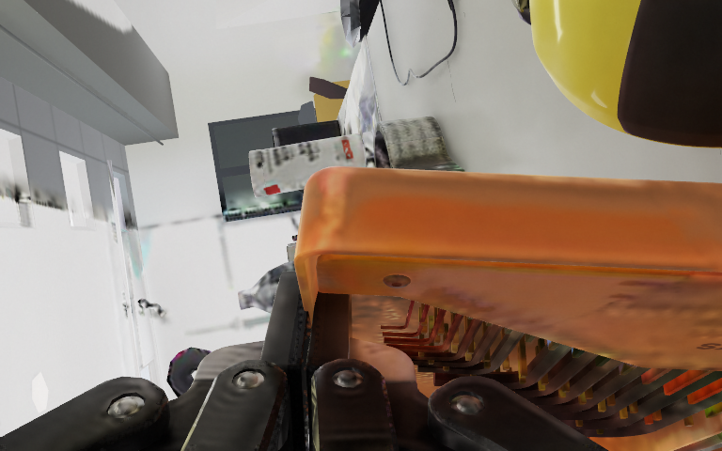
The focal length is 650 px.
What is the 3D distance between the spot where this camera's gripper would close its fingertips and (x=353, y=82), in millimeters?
1020

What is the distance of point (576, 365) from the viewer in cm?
16.5

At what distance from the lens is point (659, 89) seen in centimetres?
13.9

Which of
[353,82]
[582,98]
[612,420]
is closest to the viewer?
[582,98]

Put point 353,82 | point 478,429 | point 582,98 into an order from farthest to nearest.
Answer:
point 353,82
point 582,98
point 478,429

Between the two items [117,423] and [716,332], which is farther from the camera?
[716,332]

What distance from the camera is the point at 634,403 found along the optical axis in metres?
0.205

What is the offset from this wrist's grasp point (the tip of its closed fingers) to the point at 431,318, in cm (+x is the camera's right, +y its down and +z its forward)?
(2.8, 0.5, 2.1)

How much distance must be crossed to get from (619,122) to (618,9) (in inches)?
1.10

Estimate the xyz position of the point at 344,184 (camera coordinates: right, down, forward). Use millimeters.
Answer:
(-3, -7, 110)

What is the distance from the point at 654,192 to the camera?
0.111m

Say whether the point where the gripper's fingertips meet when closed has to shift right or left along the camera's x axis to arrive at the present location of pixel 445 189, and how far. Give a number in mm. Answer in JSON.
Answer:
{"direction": "right", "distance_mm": 24}

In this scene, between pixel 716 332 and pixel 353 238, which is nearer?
pixel 353 238

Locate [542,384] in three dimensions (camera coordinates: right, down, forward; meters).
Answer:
(0.050, 0.044, 0.180)

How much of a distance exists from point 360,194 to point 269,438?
0.041 metres

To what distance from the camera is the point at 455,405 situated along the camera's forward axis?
10.0 centimetres

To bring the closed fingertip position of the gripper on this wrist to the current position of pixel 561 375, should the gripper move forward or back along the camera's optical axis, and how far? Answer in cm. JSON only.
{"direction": "forward", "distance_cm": 2.4}

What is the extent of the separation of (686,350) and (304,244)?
8.9cm

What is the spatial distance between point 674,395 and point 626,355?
0.057m

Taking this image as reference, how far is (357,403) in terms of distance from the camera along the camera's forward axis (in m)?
0.099

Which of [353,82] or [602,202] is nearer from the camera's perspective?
[602,202]

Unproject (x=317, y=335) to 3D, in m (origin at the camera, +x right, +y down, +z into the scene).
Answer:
(-0.008, 0.020, 0.121)

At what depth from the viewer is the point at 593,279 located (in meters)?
0.110

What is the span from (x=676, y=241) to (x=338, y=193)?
0.182 feet

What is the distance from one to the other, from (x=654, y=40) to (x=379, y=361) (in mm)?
85

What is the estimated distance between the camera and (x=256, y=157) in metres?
1.156

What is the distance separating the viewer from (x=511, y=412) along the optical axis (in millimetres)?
97
